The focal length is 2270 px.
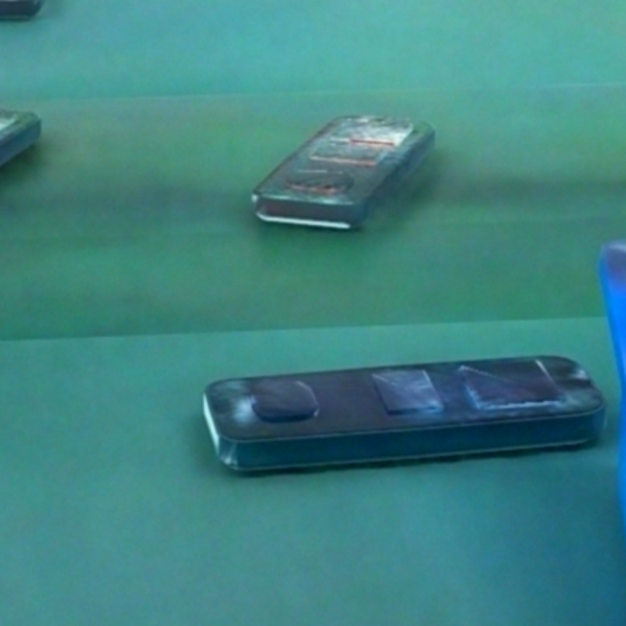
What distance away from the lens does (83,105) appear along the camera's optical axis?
1036 millimetres

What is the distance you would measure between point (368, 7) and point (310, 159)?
34.8cm

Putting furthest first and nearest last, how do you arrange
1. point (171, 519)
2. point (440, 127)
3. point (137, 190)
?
point (440, 127) > point (137, 190) > point (171, 519)

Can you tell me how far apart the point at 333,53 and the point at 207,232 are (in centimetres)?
30.7

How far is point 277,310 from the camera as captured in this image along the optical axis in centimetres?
79.5

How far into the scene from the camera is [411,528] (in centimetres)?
61.4

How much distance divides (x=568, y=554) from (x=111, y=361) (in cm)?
19.0

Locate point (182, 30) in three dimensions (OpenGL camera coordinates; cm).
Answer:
(-6.9, 14.9, -120.6)

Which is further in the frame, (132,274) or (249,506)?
(132,274)

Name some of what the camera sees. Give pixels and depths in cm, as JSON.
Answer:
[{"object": "grey phone", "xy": [298, 193], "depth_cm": 87.8}, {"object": "dark phone", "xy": [316, 419], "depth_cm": 65.4}]

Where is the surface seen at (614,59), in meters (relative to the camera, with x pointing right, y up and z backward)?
(0.151, 0.127, -1.142)

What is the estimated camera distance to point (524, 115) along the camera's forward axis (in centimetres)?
101.4

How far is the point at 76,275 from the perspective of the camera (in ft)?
2.722

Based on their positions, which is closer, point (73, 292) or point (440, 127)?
point (73, 292)

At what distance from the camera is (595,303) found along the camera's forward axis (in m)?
0.797

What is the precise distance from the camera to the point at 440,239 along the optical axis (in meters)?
0.862

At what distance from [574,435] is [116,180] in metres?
0.329

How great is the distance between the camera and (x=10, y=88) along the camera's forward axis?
1.104 metres
